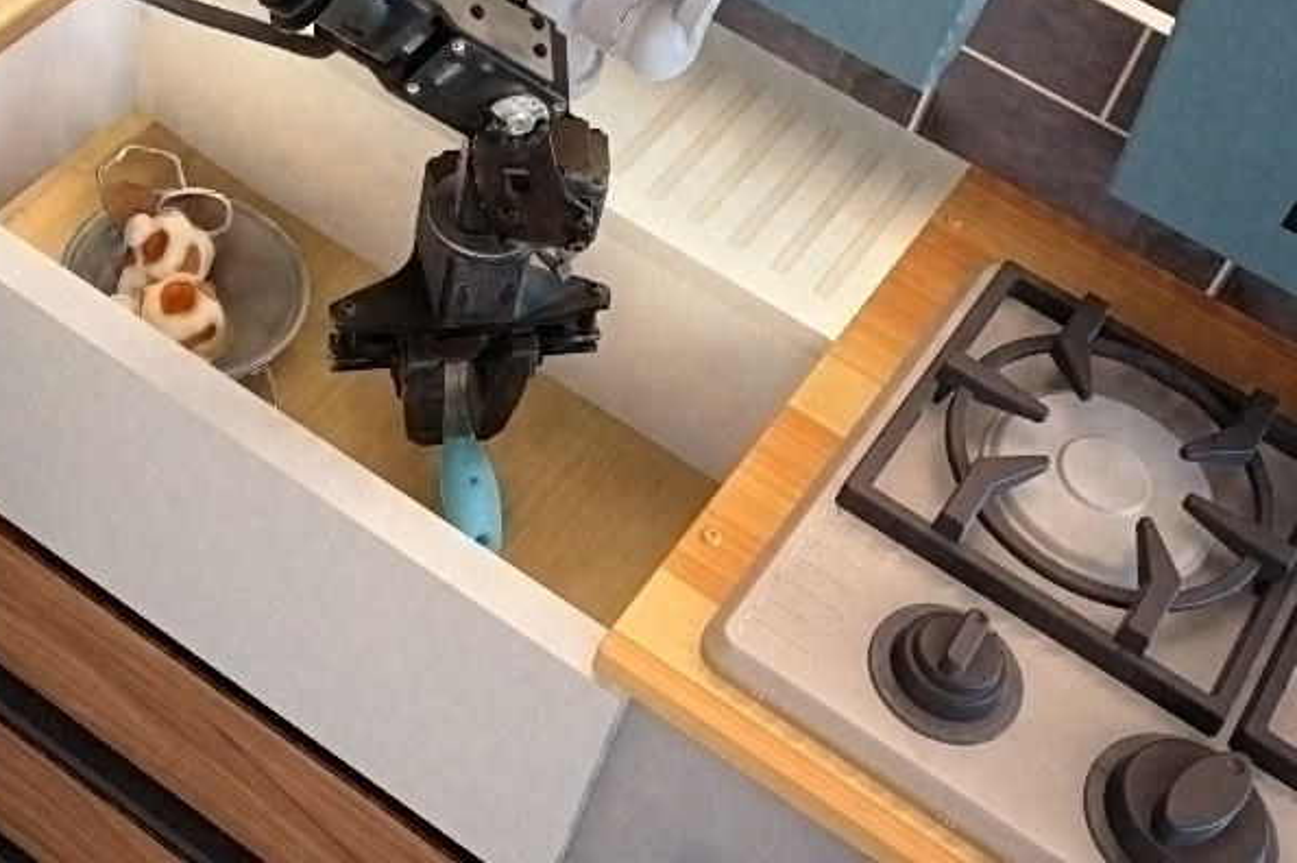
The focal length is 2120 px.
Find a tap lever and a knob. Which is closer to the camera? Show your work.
Tap lever: pixel (663, 27), depth ≈ 76.5 cm
Knob: pixel (971, 659), depth ≈ 63.4 cm
Comparison: 63.4 < 76.5
Closer: knob
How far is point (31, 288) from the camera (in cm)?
72.5
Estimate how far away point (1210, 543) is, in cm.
69.4
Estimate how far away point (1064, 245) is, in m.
0.799
